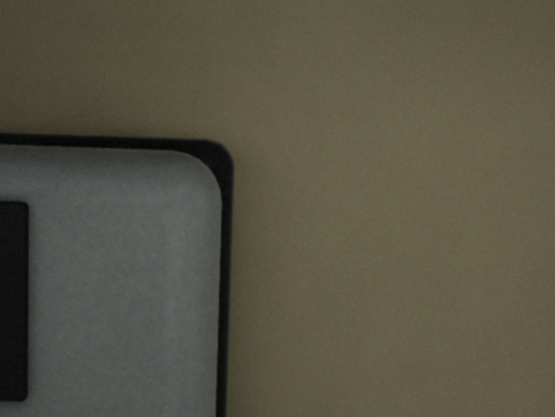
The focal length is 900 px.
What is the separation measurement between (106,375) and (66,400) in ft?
0.117

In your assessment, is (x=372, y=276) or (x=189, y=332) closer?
(x=189, y=332)

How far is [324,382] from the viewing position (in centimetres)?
88.2

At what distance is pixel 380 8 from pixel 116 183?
324 millimetres

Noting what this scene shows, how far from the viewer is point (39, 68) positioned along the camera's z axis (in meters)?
0.844

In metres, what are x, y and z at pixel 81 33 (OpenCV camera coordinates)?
(-0.182, -0.162, 0.841)

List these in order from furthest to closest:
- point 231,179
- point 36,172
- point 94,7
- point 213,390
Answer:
1. point 94,7
2. point 231,179
3. point 213,390
4. point 36,172

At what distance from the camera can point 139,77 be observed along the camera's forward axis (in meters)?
0.846

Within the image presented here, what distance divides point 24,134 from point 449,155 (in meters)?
0.389

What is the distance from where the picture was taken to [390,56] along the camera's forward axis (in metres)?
0.846

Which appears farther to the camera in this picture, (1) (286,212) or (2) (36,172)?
(1) (286,212)

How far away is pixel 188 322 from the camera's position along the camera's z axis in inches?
26.79

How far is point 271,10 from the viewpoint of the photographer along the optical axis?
0.840 m

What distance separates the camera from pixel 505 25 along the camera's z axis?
2.771ft

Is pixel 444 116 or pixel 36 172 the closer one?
pixel 36 172

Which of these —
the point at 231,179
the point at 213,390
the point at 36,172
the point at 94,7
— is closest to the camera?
the point at 36,172

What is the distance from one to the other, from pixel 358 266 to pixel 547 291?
0.186 meters

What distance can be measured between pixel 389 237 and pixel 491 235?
0.099 meters

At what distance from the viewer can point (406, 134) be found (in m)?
0.855

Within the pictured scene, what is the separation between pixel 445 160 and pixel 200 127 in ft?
0.768

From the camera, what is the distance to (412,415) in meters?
0.887

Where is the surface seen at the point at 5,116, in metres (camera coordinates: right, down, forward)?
(-0.254, -0.086, 0.849)

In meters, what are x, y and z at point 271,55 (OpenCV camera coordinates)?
(-0.005, -0.143, 0.845)
